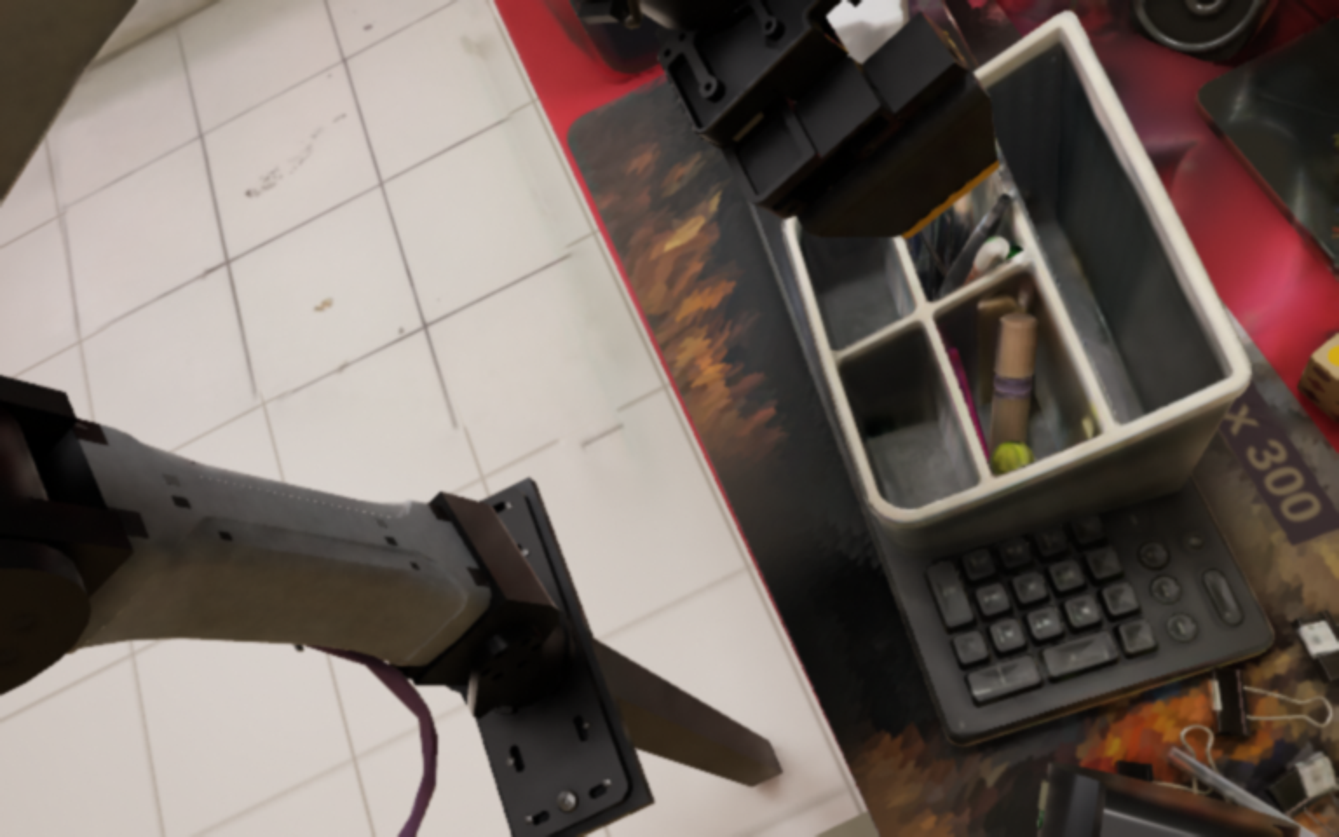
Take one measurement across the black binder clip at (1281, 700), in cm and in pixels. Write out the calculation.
Actual span ≈ 5.6 cm
Edges: (1209, 700), (1328, 700)
Apparent span = 1328 − 1209 = 119 px
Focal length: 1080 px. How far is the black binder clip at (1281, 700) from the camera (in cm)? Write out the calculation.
Distance from the camera = focal length × actual span ÷ apparent span = 1080 × 5.6 ÷ 119 = 50.8 cm
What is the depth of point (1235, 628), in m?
0.528
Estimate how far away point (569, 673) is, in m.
0.615
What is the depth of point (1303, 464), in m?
0.567
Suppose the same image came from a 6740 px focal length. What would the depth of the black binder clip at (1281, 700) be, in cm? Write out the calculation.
Distance from the camera = focal length × actual span ÷ apparent span = 6740 × 5.6 ÷ 119 = 317.2 cm
